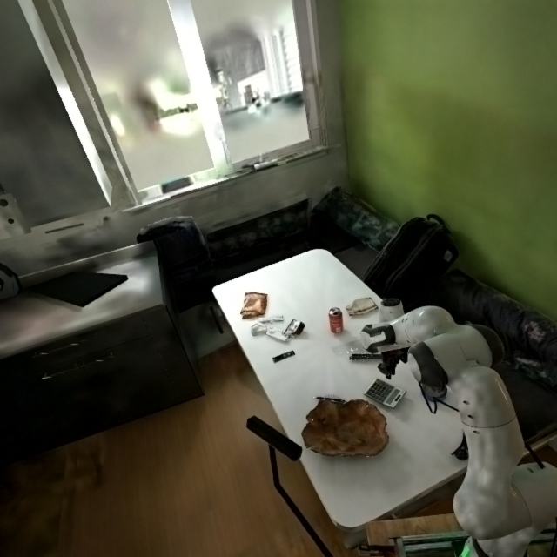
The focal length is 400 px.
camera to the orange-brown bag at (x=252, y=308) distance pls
Approximately 2.17 m.
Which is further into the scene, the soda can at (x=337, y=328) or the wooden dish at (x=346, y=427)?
The soda can, I'd say.
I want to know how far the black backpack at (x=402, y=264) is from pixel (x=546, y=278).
Straight line: 0.67 m.
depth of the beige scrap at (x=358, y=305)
It's about 2.06 m away.
